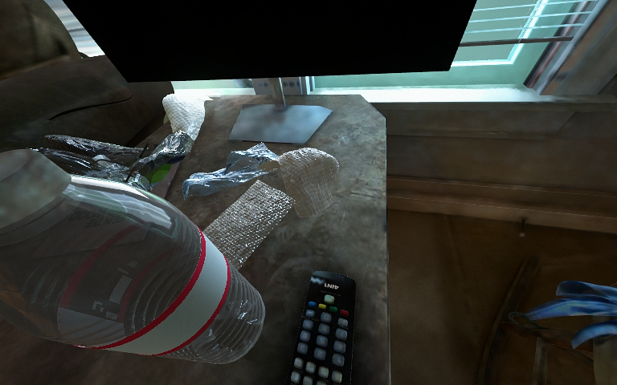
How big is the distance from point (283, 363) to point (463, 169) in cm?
88.6

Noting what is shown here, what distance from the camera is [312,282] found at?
0.196m

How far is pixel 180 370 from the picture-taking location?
0.596 ft

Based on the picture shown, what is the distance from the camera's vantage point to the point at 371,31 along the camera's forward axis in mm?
286

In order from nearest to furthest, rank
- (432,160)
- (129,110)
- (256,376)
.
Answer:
(256,376), (129,110), (432,160)

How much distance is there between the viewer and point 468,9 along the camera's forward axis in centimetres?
25.1

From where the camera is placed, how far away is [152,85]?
510 mm

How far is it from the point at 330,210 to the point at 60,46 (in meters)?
0.686

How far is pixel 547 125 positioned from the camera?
55.7 cm

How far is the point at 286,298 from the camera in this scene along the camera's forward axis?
21.2cm

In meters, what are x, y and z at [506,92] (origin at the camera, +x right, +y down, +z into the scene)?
(0.522, -0.264, 0.538)

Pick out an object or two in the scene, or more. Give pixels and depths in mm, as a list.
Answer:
- black tv remote (332, 357): 157 mm
- water bottle (166, 284): 84 mm
- clear plastic packaging (145, 169): 262 mm
- bubble wrap (308, 180): 261 mm

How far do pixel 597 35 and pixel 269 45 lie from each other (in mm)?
667

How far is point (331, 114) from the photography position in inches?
18.30

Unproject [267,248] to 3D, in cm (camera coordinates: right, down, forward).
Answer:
(-5.2, 7.0, 25.4)

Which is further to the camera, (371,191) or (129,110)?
(129,110)

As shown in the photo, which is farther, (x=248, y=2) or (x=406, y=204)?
(x=406, y=204)

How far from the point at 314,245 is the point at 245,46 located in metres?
0.333
